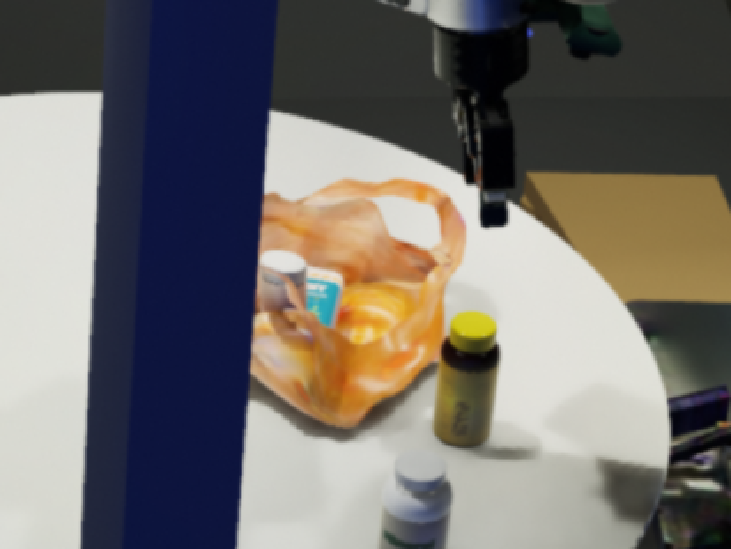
Question: Compute the norm of the vector from the white bottle at (416,544) to the yellow bottle at (455,402).
A) 31 cm
B) 18 cm
C) 11 cm
D) 6 cm
Answer: B)

Question: Compute the norm of the vector from the surface at (517,271) to the surface at (530,526).
A) 37 cm
B) 58 cm
C) 23 cm
D) 15 cm
Answer: A)

Question: Compute the norm of the vector from the surface at (434,409) to the surface at (650,255).
A) 413 cm
B) 241 cm
C) 141 cm
D) 705 cm
Answer: C)

Question: Compute the norm of the vector from the surface at (677,197) to the surface at (542,183).
A) 11 cm
B) 16 cm
Answer: B)

Question: Checking: how far is the surface at (434,409) from my camera right now?
A) 335 cm
B) 224 cm
Answer: A)

